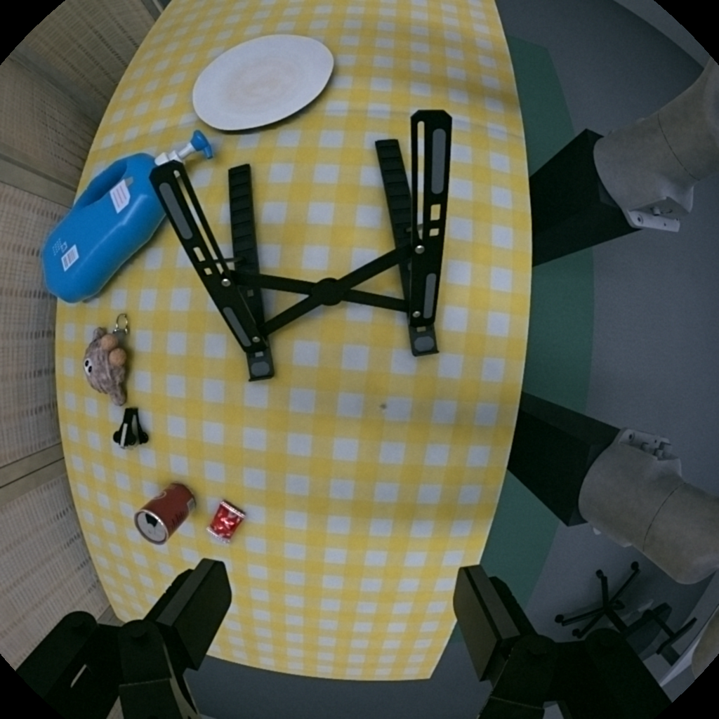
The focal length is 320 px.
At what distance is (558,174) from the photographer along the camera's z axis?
0.436 m

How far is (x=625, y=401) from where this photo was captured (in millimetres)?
1096

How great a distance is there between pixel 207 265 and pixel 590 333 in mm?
1355

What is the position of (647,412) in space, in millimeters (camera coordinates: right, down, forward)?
(1410, 259, 1103)

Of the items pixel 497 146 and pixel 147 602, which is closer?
pixel 497 146

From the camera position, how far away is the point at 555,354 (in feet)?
3.538

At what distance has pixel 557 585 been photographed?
1181 millimetres

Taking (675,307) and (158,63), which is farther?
(675,307)

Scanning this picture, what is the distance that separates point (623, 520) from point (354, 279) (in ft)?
1.480

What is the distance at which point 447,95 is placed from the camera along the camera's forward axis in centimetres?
32.6

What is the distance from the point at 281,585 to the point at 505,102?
78.4cm

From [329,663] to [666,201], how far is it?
950mm

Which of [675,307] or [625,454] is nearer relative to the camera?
[625,454]

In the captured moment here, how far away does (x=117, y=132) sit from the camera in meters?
0.324

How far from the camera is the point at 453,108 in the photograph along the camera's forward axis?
0.328 meters

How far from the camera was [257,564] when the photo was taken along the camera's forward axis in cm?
38.0

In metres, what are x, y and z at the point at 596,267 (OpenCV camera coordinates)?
(0.993, -0.384, 1.048)
